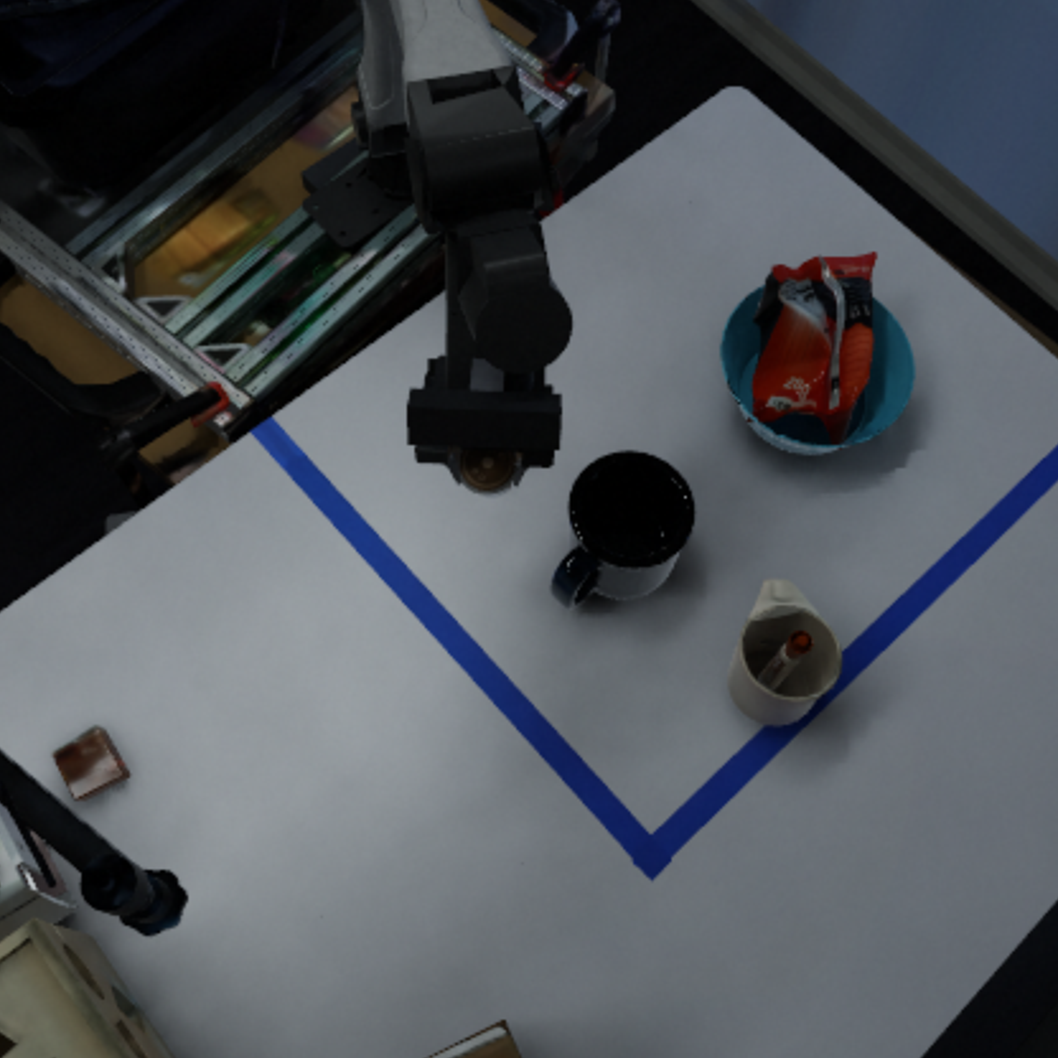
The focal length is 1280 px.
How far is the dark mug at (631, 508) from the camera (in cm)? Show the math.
Physical size ≈ 12.7 cm
Edge pixels: (612, 597), (644, 453)
Size in the image = √((644 - 612)² + (597 - 453)²) = 148 px
Depth = focal length · physical size / size in the image = 1280 · 12.7 / 148 = 109.8 cm
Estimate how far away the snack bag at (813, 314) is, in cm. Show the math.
Physical size ≈ 13.8 cm
Edge pixels: (808, 413), (816, 257)
Size in the image = √((816 - 808)² + (413 - 257)²) = 156 px
Depth = focal length · physical size / size in the image = 1280 · 13.8 / 156 = 113.2 cm
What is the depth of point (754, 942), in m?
1.009
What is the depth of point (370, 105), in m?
1.084
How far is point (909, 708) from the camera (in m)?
1.095
